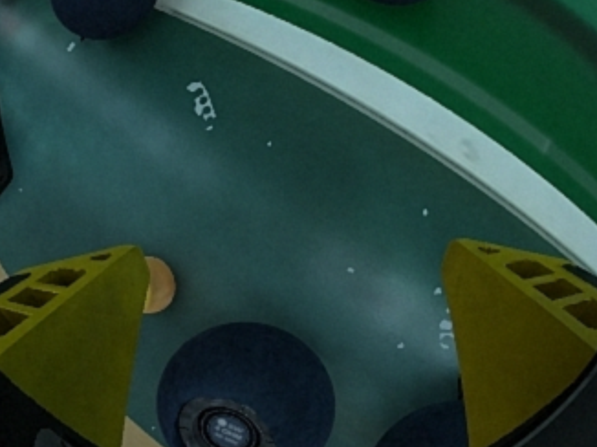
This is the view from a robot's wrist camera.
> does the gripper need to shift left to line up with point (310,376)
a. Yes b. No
b. No
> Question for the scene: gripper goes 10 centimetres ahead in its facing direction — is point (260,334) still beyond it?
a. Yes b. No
b. No
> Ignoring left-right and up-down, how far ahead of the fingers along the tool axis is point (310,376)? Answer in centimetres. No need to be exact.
3 centimetres.
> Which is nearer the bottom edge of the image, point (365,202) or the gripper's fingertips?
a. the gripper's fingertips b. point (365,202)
a. the gripper's fingertips
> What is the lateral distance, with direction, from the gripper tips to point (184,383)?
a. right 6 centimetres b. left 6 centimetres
b. left 6 centimetres
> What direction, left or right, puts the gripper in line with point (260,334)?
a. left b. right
a. left
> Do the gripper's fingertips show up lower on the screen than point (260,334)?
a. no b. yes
a. no
